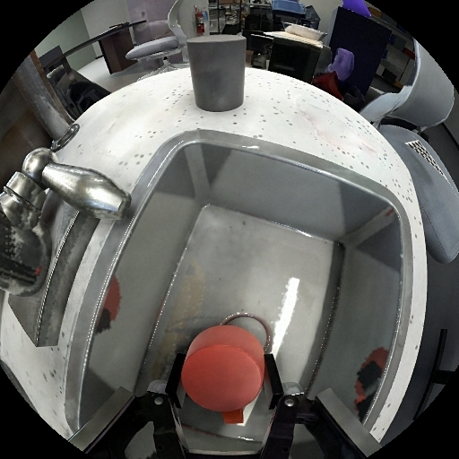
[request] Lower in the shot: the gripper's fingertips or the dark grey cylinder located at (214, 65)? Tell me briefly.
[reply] In the shot, the gripper's fingertips appear lower than the dark grey cylinder located at (214, 65).
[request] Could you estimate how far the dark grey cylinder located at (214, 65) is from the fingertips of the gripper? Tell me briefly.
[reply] About 203 mm straight-line.
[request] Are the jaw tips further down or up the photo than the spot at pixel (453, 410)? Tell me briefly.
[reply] In the photo, the jaw tips appear further up.
